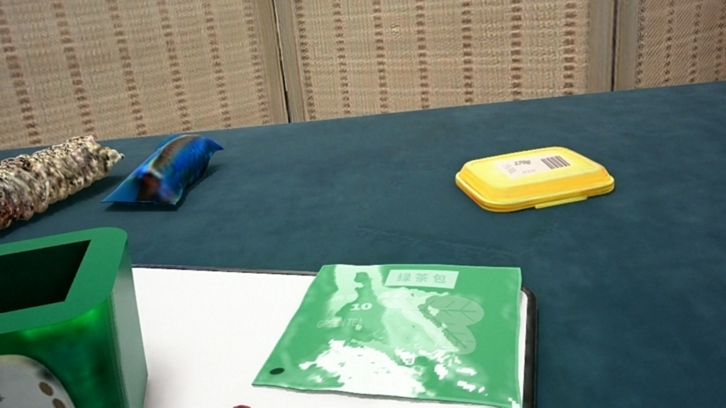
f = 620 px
Checking: how far is the green packet at column 435, row 350 from my camera right now, in inches? Leave out the unit.
9
Checking: how far is the blue packet at column 173, row 170 from my camera right now, in inches? Leave out the unit.
18
Checking: how far is the spot at column 468, row 273 from my camera right now, in inches? Leave out the unit.
11
Checking: how far is the spot at column 98, row 261 from my camera right now, in inches? Leave out the unit.
8
Checking: how far is the spot at column 444, row 399 from my camera right now, in inches? Leave out the unit.
8
Checking: how far is the spot at column 595, row 50 from my camera right now, in inches? Leave out the unit.
28
i need the depth for the spot at column 120, row 53
Use inches. Leave out the unit.
31
Is the spot at column 7, row 398 farther from the camera than the spot at column 325, row 40? Reply YES or NO.
NO
